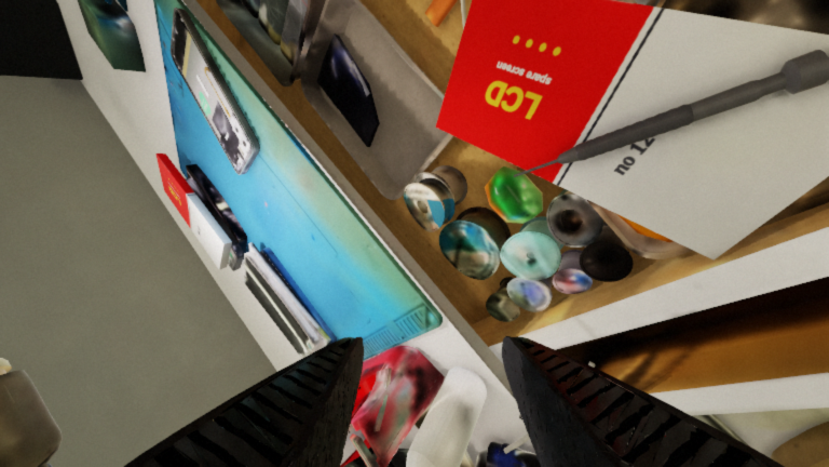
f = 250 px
> Would lining up on the white bottle mean heading right?
1. Yes
2. No
1
> Would lining up on the small round container near x=581, y=221 mean heading right?
1. No
2. Yes
2
> Would lining up on the open silver smartphone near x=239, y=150 mean heading right?
1. No
2. Yes
1
> Would lining up on the grey screwdriver mean heading right?
1. Yes
2. No
1
> Would lining up on the spot at pixel x=364, y=374 mean heading right?
1. Yes
2. No
2
> Would lining up on the spot at pixel x=407, y=419 mean heading right?
1. No
2. Yes
1
> What lateral offset do the fingertips have to make up to be aligned with the spot at pixel x=741, y=252?
1. right: 152 millimeters
2. left: 152 millimeters
1
